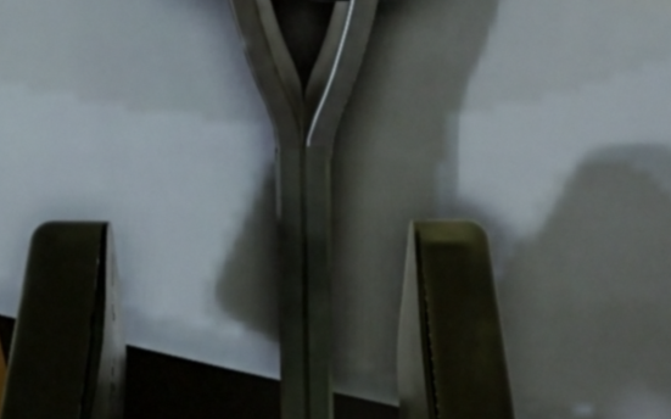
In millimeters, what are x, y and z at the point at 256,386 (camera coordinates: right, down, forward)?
(-17, 38, 311)

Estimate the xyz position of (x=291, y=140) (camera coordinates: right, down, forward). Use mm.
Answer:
(-4, -6, 137)

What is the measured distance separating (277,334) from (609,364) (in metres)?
0.04

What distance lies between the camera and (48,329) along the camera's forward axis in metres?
0.12

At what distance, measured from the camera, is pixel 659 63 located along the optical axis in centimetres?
15.3

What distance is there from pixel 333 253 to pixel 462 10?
1.17 inches

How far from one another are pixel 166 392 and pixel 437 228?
0.627ft

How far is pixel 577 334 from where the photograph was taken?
6.37 inches

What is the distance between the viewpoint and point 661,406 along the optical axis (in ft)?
0.54

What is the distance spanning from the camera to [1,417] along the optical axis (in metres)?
0.11

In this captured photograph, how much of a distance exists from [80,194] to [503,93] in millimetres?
46

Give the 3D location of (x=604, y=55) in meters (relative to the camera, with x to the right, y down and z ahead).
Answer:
(0.028, -0.016, 0.152)

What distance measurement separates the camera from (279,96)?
0.14m

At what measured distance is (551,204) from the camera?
157 millimetres

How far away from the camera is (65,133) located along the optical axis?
0.15 m

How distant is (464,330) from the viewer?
0.396 ft
